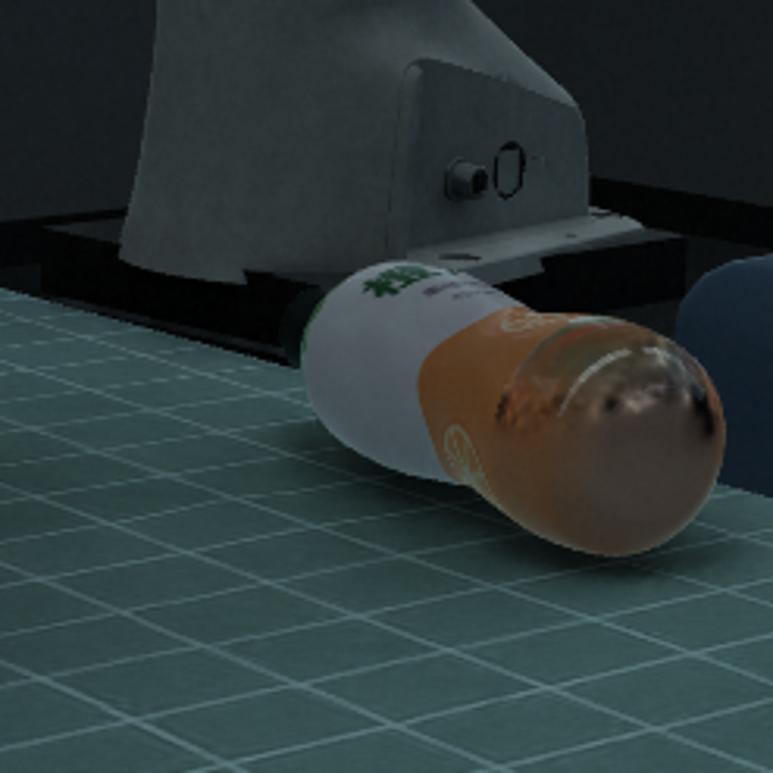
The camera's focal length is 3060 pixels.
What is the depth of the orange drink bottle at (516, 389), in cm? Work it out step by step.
Physical size ~ 5.5 cm
Edge pixels: (476, 491), (547, 313)
Size in pixels = sqrt((547 - 476)**2 + (491 - 313)**2) = 192 px
Depth = focal length * physical size / size in pixels = 3060 * 5.5 / 192 = 87.7 cm
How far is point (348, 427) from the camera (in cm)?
93.8
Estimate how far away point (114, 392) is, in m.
1.05
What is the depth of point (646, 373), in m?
0.84
